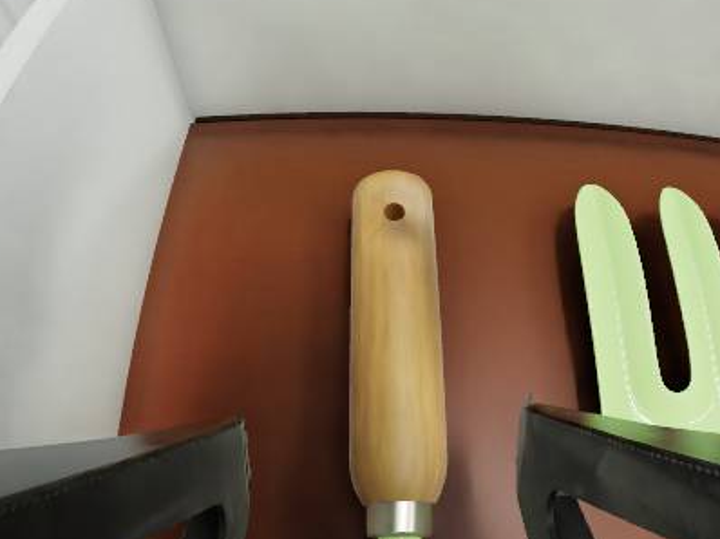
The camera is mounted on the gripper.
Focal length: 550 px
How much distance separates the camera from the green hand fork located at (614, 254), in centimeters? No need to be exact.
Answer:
14 centimeters
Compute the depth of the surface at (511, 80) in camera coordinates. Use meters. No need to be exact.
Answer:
0.17 meters
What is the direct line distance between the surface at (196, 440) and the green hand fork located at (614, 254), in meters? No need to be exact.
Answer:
0.12 meters
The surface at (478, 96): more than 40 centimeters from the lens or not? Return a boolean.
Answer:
false
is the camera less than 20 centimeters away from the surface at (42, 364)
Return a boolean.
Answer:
true
